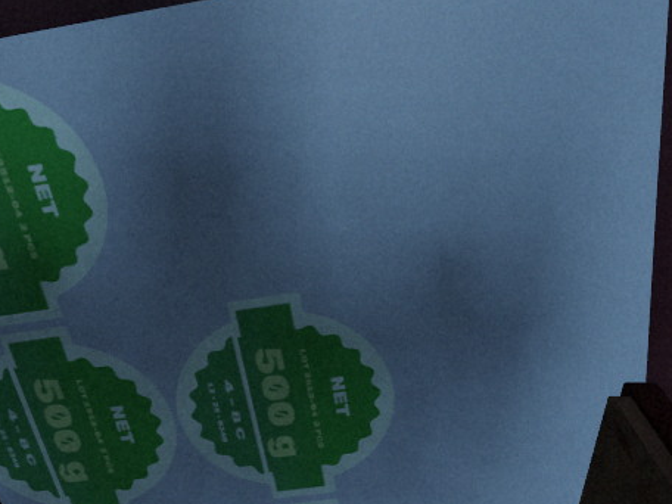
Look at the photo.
In a straight line, how far is the spot at (x=236, y=385) from the fingertips? Round it.
8 cm.
What's the approach distance from the fingertips to the spot at (x=391, y=310)? Round it.
7 cm.
Relative to the hand, does the spot at (x=391, y=310) fall on the left or right?
Right.
